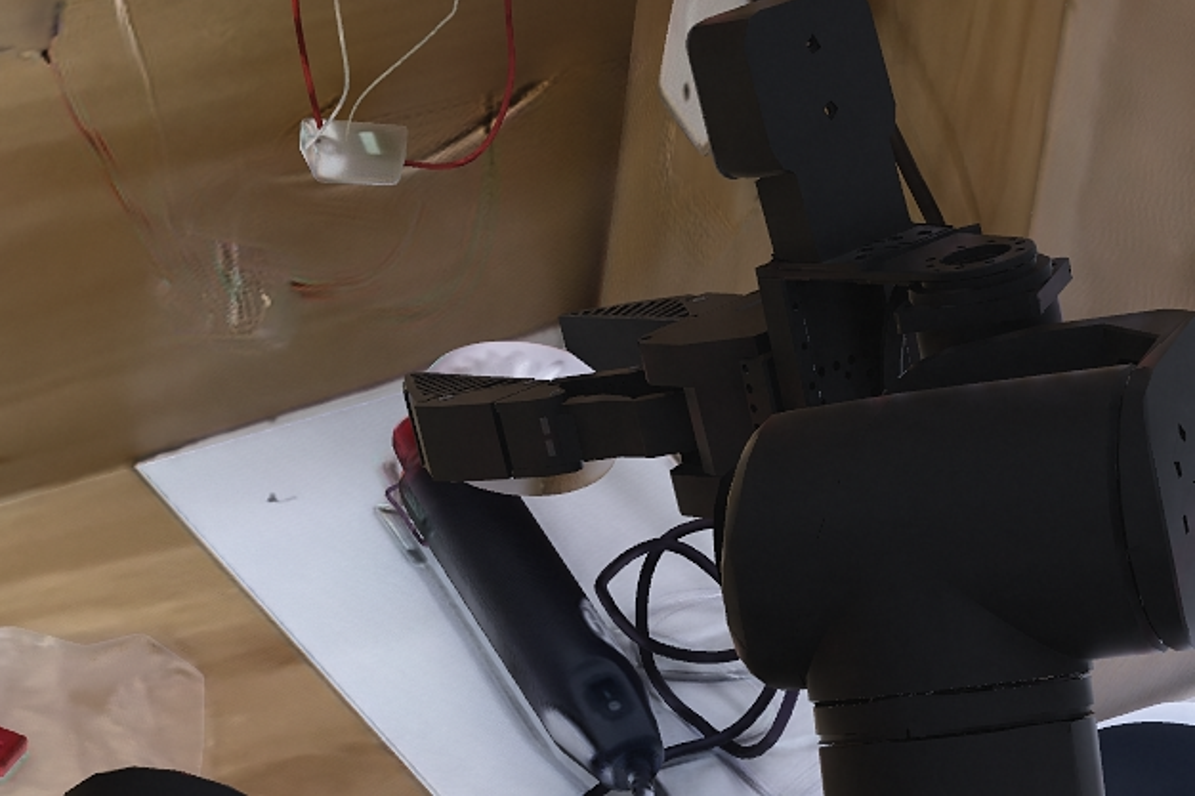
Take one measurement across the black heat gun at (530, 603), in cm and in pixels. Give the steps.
True size ≈ 4.0 cm
Endpoints: (484, 635), (572, 575)
Size in pixels = √((572 - 484)² + (635 - 575)²) = 107 px
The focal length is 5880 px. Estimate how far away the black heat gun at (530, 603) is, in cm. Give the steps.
Distance from the camera = focal length × true size / size in pixels = 5880 × 4.0 / 107 = 219.8 cm
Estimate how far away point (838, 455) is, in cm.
155.8
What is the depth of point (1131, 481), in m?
1.521
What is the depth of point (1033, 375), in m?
1.613
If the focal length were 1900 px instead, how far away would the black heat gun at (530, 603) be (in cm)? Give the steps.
Distance from the camera = focal length × true size / size in pixels = 1900 × 4.0 / 107 = 71.0 cm
